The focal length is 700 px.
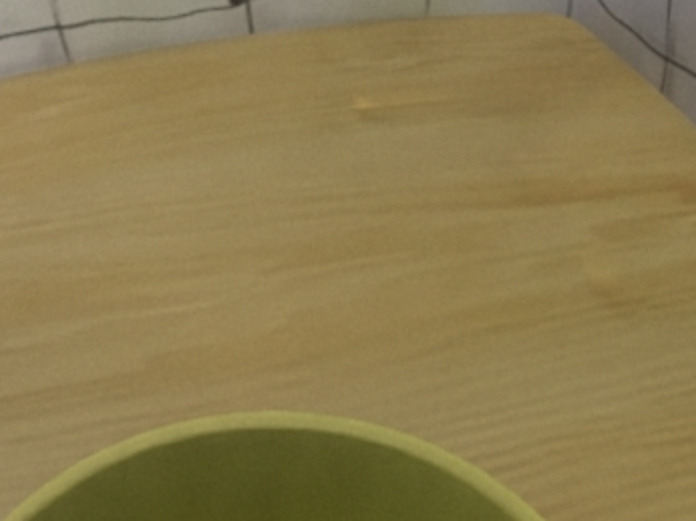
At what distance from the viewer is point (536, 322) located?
247mm

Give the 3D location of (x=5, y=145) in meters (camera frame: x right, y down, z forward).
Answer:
(-0.187, -0.064, 0.346)

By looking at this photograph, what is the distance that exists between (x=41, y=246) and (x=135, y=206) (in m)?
0.046

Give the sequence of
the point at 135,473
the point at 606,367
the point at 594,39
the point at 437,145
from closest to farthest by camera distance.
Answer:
the point at 135,473, the point at 606,367, the point at 437,145, the point at 594,39

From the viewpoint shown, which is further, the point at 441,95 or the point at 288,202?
the point at 441,95

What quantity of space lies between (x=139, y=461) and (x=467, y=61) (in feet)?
1.197

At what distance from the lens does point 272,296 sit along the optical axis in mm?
258

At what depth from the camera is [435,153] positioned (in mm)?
330

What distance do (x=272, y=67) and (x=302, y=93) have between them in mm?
40

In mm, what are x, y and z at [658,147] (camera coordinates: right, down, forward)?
(164, -61, 340)

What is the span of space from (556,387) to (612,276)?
2.58 inches

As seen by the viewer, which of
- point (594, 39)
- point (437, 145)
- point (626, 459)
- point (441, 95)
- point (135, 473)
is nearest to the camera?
point (135, 473)

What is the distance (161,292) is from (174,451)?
17.3cm

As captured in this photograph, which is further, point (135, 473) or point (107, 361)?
point (107, 361)

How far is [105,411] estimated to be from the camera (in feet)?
0.714

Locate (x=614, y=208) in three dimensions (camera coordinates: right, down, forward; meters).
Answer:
(0.121, -0.025, 0.300)

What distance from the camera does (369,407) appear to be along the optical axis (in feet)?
0.722

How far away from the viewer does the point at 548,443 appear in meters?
0.208

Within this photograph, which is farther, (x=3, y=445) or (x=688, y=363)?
(x=688, y=363)

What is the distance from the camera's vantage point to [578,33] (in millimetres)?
451

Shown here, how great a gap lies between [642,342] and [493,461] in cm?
8.0

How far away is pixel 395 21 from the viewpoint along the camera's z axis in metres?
0.456

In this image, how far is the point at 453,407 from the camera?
220 mm
